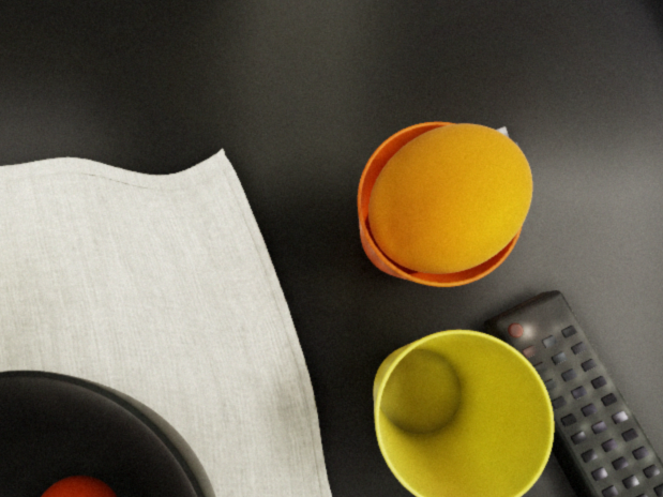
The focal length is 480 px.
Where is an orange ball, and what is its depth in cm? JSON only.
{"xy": [470, 187], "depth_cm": 18.5}
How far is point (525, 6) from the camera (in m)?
0.326
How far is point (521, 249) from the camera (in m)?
0.303
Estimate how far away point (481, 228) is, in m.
0.188
